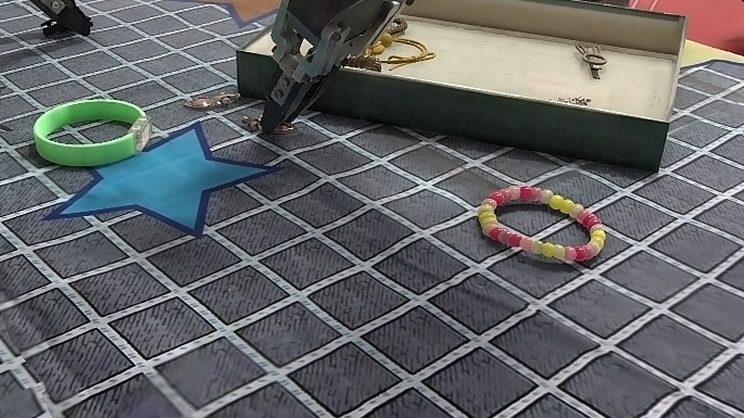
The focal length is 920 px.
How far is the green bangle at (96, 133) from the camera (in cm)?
55.7
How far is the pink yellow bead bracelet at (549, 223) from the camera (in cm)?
49.3
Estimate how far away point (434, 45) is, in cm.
73.0
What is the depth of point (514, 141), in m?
0.582
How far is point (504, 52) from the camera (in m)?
0.720
